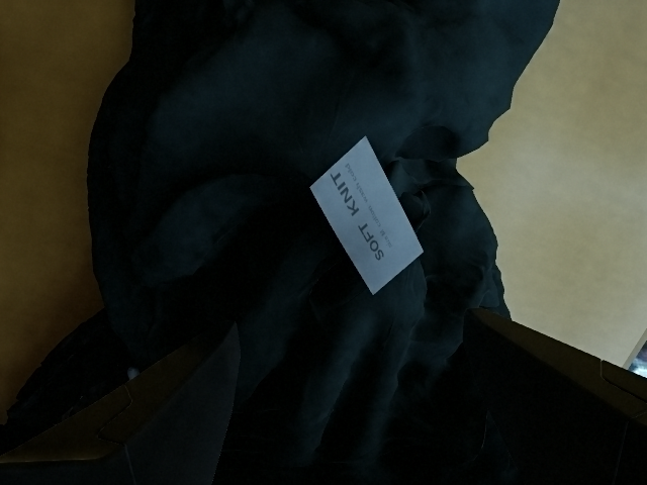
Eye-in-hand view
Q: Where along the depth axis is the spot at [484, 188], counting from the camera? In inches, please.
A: About 10.2 in.
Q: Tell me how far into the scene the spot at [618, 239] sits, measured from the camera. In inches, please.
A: Looks like 11.6 in.
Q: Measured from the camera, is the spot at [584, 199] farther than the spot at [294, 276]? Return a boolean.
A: true
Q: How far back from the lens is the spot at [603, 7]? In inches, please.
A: 9.3 in, roughly.
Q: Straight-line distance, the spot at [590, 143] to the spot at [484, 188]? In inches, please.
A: Somewhere around 2.9 in.
